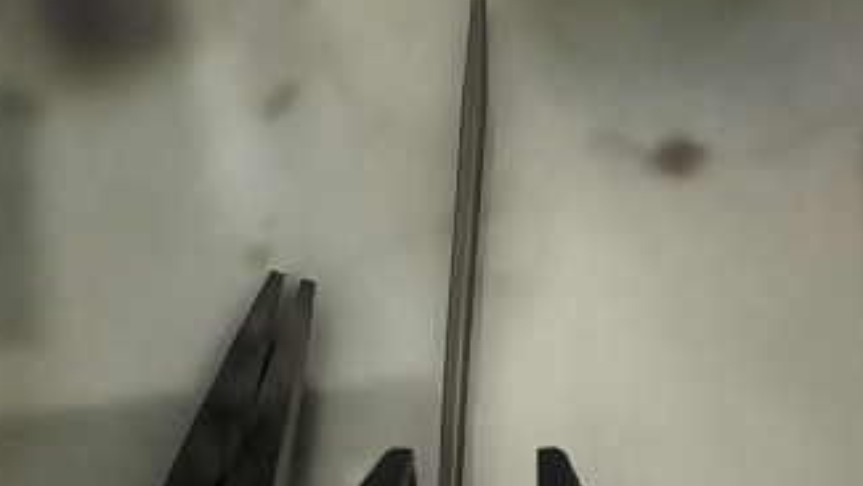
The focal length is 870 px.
How far ahead of the fingertips is the long thin metal rod at <450, 423>, measured along the gripper's pointing direction? Answer in a sentence.
The forward distance from the fingertips along the tool axis to the long thin metal rod at <450, 423> is 2.4 cm.
